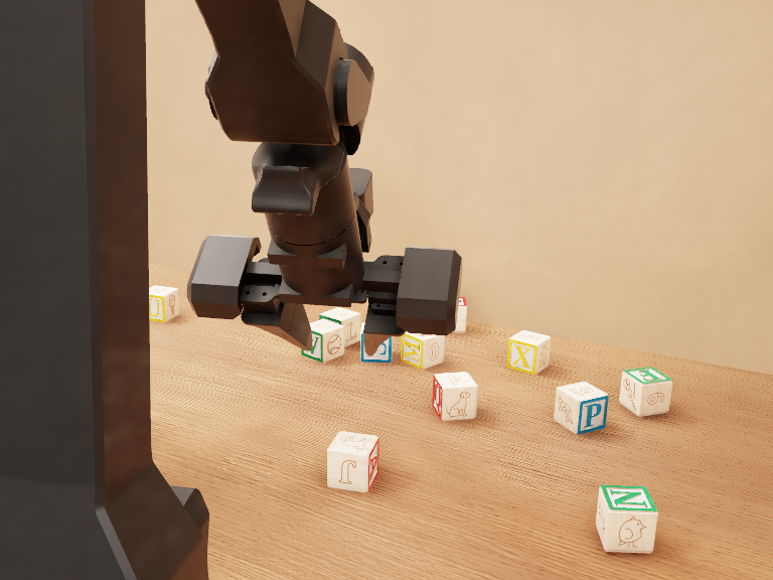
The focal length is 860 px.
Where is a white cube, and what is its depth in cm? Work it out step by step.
Pixel: (617, 504)
Opposite edges: (625, 552), (628, 485)
Size in the image = √((628 - 625)² + (552 - 485)²) = 67 px
True size ≈ 4.1 cm
Depth = focal length × true size / size in the image = 860 × 4.1 / 67 = 52.6 cm
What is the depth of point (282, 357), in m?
0.81
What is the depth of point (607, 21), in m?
0.78
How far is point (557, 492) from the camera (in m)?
0.59
